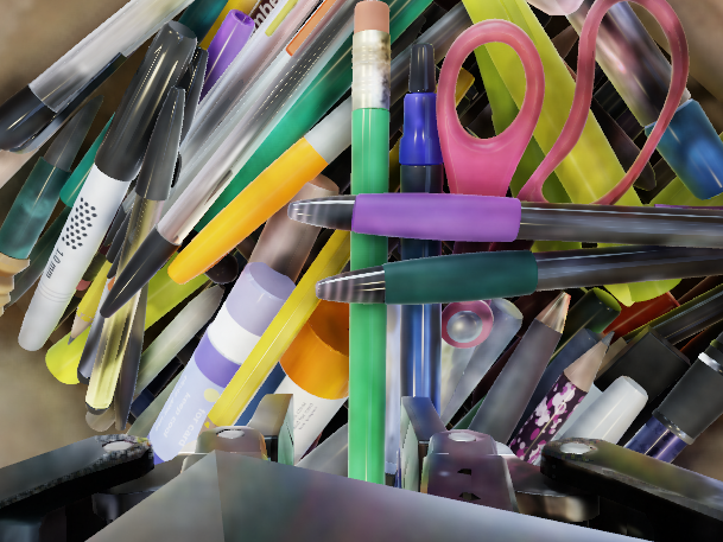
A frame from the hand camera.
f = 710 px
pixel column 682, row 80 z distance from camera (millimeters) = 152
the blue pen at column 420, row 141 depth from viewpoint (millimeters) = 169
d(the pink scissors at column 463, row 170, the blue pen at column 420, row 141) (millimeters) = 12
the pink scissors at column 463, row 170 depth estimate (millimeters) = 169
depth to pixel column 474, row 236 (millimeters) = 162
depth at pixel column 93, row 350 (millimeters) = 228
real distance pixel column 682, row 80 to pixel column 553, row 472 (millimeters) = 91
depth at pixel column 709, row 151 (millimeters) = 173
